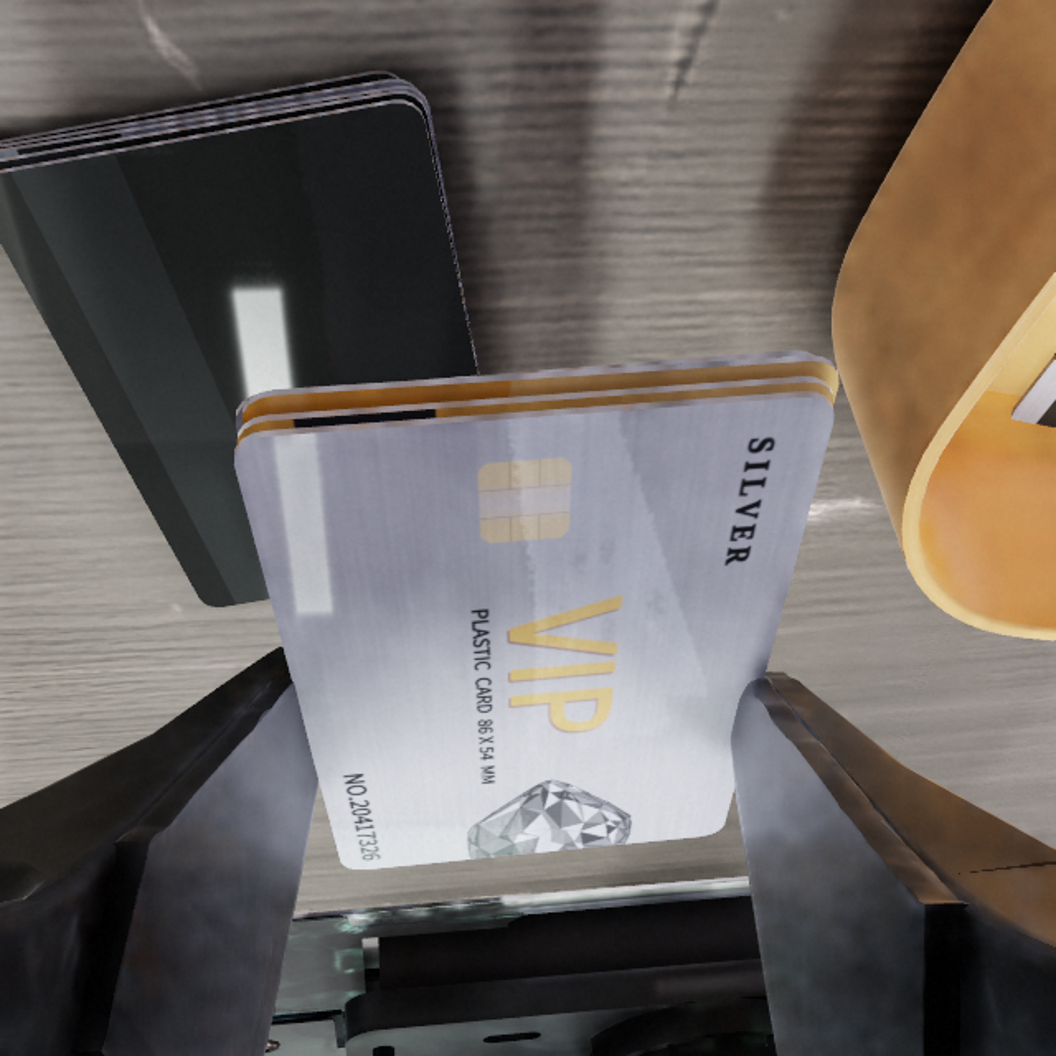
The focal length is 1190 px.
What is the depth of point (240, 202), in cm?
14.5
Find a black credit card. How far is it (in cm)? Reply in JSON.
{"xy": [375, 75], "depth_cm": 14.1}
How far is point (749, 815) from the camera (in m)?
0.139
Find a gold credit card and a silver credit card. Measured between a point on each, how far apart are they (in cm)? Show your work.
Gold credit card: pixel (560, 381), depth ≈ 10.5 cm
Silver credit card: pixel (606, 566), depth ≈ 12.1 cm
Difference across the image ≈ 1.8 cm
Depth difference = 12.1 − 10.5 = 1.6 cm
Total distance = √(difference across the image² + depth difference²) = √(1.8² + 1.6²) = 2.4 cm
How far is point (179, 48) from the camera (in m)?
0.138
